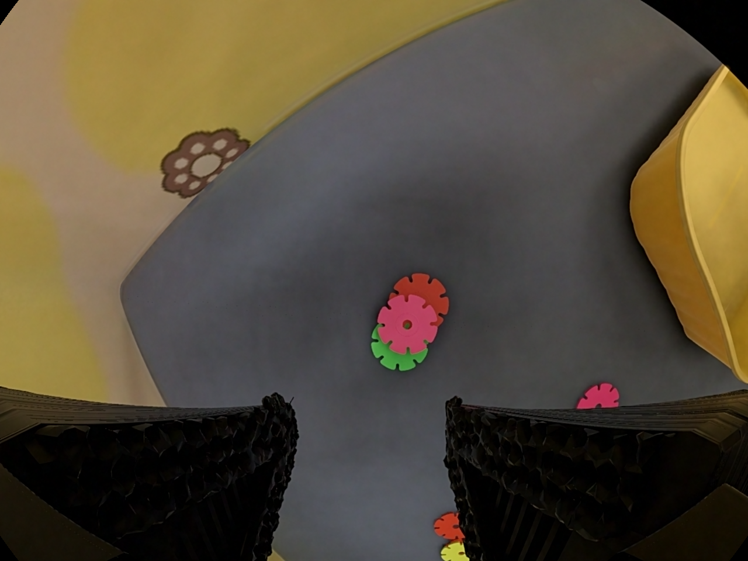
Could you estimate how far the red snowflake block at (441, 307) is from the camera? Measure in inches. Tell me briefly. 6.6 inches, roughly.
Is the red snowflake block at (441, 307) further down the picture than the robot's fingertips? No.
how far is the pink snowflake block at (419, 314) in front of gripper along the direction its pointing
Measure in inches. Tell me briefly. Close to 3.4 inches.
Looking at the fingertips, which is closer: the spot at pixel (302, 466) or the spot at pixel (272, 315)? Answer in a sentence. I'd say the spot at pixel (272, 315).
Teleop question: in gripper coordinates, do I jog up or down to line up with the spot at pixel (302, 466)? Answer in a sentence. Move down.
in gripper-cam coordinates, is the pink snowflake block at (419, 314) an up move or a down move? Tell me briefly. Up, toward the pink snowflake block at (419, 314).
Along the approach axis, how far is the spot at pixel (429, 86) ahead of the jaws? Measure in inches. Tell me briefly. 3.5 inches more.
